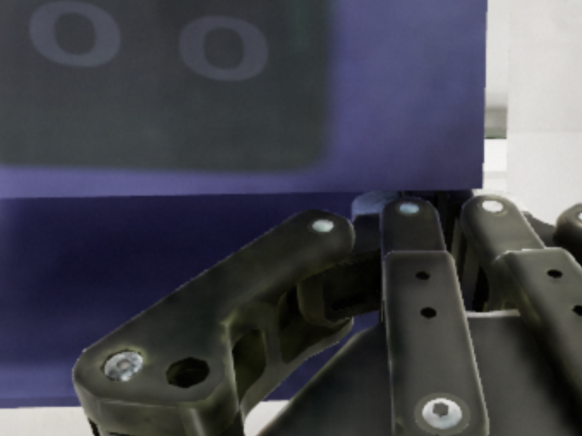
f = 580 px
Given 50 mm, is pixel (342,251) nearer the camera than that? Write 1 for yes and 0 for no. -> 0
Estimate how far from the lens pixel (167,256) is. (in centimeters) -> About 19.8 cm from the camera.
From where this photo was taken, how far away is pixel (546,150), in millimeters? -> I'd say 278 mm.
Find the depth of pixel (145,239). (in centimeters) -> Its depth is about 21.1 cm.
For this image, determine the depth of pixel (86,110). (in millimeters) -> Estimated at 124 mm.
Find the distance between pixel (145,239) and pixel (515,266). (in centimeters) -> It's about 14.8 cm.
